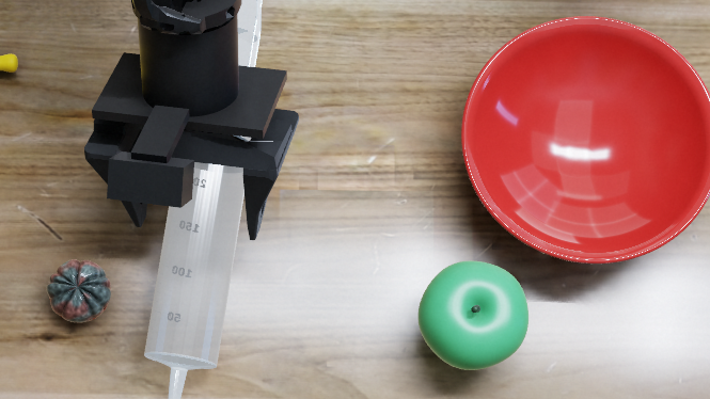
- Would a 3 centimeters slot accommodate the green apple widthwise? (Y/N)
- N.
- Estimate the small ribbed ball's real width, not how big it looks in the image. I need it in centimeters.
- 4.1 centimeters.
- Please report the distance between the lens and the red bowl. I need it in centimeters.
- 101.2 centimeters.
